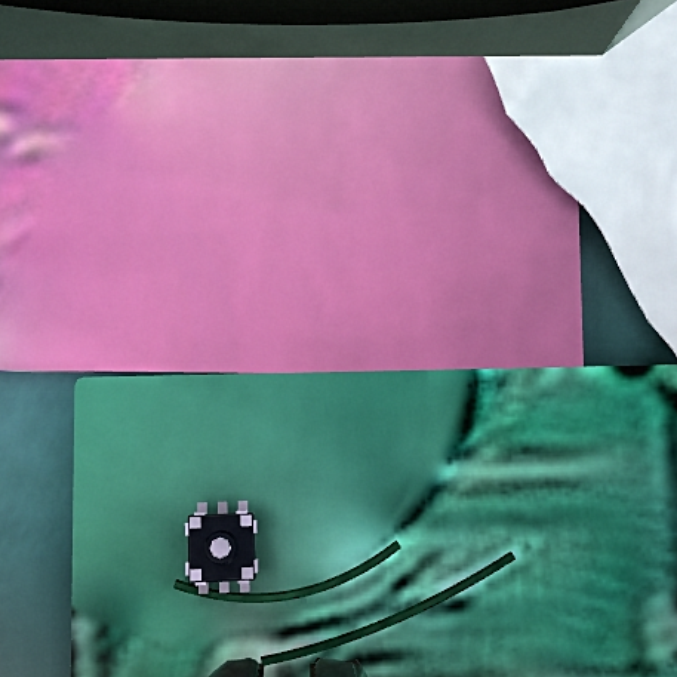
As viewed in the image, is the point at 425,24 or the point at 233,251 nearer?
the point at 425,24

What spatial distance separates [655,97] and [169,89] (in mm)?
62

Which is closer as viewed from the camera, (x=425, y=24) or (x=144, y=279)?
(x=425, y=24)

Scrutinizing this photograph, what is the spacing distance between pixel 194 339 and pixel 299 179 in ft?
0.081

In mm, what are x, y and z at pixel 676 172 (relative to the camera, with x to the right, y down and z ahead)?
(42, -21, 121)

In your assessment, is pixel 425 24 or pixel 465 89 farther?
pixel 465 89

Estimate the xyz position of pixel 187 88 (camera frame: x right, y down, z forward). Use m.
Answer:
(-0.020, -0.033, 0.125)

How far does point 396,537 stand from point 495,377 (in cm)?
2.3

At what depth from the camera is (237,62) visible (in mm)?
125

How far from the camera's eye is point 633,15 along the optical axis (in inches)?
0.68

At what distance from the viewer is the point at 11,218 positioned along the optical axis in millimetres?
120

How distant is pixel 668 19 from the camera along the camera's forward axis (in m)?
0.120

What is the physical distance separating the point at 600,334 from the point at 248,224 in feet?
0.154

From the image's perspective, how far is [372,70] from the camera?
0.414 feet

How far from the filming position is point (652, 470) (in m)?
0.118

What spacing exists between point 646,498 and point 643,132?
4.5cm

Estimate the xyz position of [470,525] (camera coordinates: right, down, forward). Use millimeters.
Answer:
(16, 22, 116)

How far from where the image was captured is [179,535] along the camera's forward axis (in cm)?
11.4

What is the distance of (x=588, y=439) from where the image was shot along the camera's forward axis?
4.66 inches

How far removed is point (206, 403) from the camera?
11.7 centimetres
